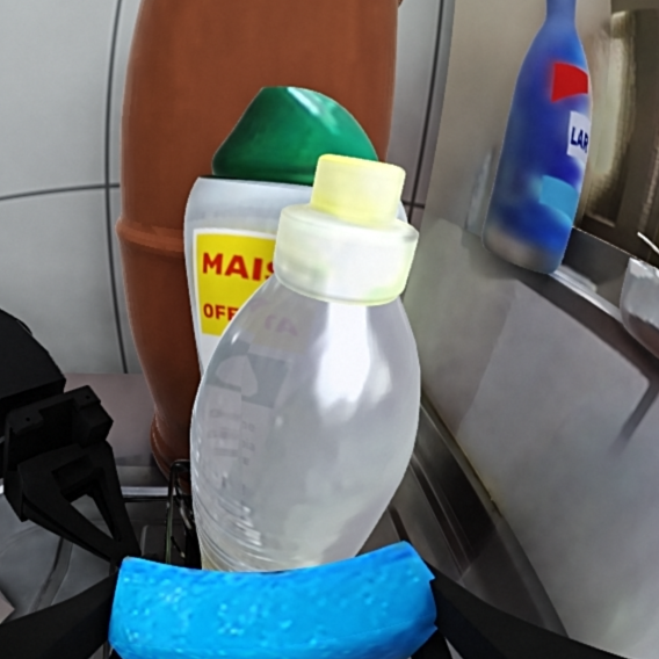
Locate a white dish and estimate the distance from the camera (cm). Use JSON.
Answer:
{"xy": [645, 298], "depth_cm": 14.2}

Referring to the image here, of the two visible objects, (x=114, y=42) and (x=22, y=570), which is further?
(x=114, y=42)

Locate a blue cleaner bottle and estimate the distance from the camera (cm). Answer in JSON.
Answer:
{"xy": [528, 174], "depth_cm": 20.3}

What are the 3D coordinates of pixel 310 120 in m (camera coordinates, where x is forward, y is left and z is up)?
(0.085, 0.004, 0.055)

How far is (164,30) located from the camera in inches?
5.03

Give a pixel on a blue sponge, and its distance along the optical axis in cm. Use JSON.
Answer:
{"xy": [361, 624], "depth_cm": 5.7}

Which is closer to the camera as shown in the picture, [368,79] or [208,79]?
[208,79]

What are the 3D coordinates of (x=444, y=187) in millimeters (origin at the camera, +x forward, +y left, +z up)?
(365, -127, 154)

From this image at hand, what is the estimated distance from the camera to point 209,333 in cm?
10.6

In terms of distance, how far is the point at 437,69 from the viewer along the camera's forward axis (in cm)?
32.8

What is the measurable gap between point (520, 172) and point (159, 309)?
0.245 metres

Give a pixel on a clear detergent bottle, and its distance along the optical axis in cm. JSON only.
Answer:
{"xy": [305, 395], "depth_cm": 5.9}

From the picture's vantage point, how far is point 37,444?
0.169 meters

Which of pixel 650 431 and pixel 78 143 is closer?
pixel 650 431

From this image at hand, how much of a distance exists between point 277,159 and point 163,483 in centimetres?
30.4

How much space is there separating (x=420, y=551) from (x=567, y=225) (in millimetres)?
283

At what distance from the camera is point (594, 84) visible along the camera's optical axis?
0.205m

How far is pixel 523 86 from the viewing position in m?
0.189

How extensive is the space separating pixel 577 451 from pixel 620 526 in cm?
6.1

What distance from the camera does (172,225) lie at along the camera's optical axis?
0.564 feet

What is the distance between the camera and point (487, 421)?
297 millimetres
